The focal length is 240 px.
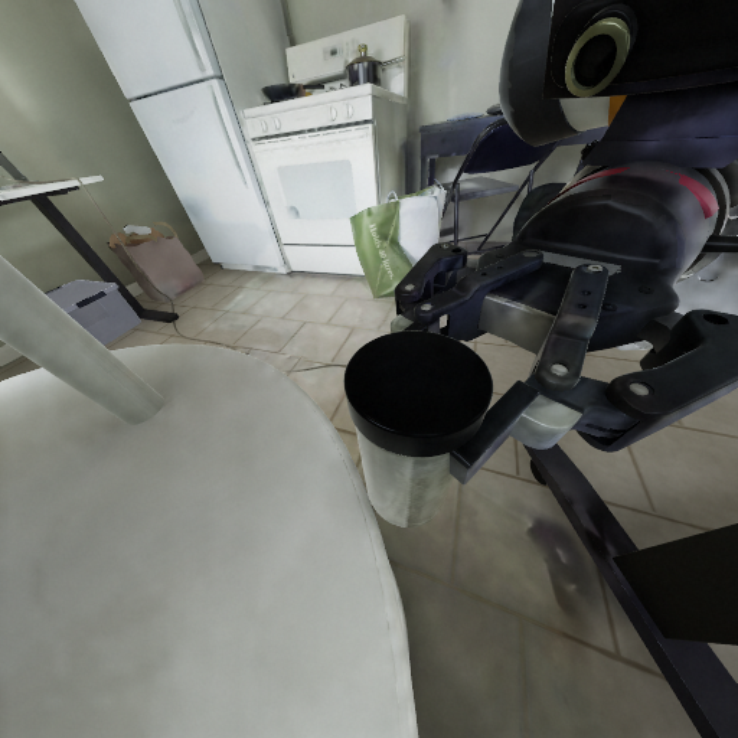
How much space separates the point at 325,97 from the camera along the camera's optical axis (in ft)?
3.89

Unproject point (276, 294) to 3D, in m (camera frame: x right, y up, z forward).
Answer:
(-0.645, 0.515, 1.693)

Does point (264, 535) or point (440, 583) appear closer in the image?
point (264, 535)

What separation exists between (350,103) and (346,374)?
5.521ft

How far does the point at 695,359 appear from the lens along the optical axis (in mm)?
72

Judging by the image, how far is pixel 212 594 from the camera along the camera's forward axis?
0.12 meters

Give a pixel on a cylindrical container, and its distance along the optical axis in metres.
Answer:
(430, 483), 0.084 metres

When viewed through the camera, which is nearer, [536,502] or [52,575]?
[52,575]

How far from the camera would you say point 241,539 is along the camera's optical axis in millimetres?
136

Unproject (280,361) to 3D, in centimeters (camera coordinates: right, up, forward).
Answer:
(-43.2, 3.9, 119.1)

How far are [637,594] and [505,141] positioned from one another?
1.50 metres

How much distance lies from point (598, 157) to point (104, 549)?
34.6 centimetres

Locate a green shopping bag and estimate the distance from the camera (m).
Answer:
(382, 247), 1.348 m

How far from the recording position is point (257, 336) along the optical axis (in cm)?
136.0

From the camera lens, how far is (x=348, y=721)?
9.1 centimetres

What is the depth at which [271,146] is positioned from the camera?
4.520ft

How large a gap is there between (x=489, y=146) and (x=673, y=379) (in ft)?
4.71

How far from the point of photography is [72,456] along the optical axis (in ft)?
0.62

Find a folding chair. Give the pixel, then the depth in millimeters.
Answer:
(496, 157), 1111 millimeters

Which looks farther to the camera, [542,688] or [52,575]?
[542,688]
